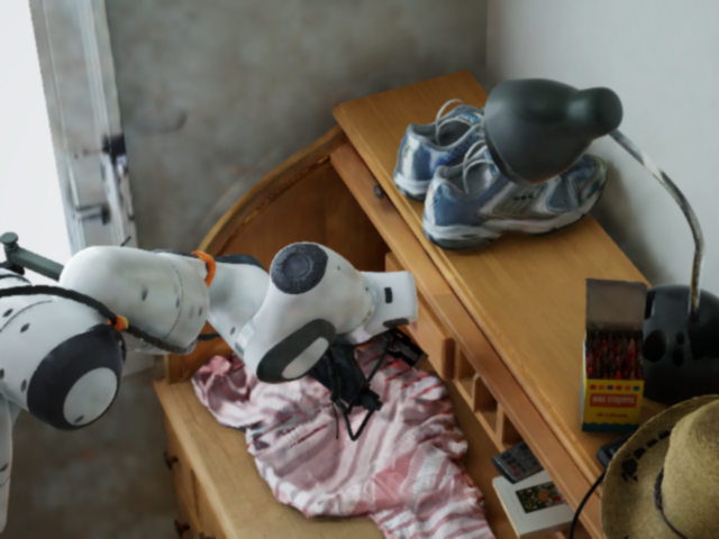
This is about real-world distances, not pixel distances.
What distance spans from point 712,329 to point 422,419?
632 millimetres

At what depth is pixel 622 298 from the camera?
196.8 centimetres

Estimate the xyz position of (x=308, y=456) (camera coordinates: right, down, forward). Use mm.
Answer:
(-75, 274, 2517)

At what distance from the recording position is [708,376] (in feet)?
6.652

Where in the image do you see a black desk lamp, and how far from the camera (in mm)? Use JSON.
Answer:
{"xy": [565, 125], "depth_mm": 1859}

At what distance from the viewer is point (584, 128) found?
6.069ft

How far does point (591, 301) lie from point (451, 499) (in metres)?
0.584

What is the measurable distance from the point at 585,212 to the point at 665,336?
1.053 ft

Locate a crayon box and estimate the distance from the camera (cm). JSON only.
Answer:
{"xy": [626, 316], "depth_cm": 197.8}

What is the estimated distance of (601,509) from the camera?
1899 millimetres

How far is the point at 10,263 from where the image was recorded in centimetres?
240.9

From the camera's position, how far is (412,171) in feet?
7.650

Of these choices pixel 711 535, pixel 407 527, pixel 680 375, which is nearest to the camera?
pixel 711 535

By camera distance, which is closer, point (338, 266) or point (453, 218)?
point (338, 266)

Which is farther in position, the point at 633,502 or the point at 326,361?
the point at 326,361

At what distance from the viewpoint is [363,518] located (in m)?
2.482

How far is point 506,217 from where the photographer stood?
2270 mm

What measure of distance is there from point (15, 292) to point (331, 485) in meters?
0.874

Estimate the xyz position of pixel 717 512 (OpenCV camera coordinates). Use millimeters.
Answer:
(374, 254, 1797)
